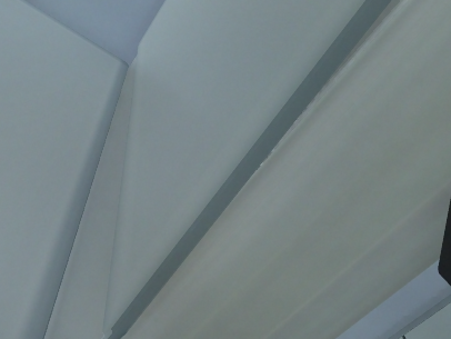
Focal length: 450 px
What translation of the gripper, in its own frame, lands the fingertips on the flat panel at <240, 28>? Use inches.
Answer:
0.5in to the right, 1.4in up, 3.6in forward
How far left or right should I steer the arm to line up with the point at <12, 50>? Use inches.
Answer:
6.3in to the left
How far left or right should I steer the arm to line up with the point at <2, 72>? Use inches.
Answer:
6.0in to the left
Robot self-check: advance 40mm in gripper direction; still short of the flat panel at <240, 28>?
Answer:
yes
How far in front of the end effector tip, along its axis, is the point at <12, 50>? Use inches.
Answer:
11.9in
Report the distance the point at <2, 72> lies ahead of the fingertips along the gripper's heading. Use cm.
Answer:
26.2cm
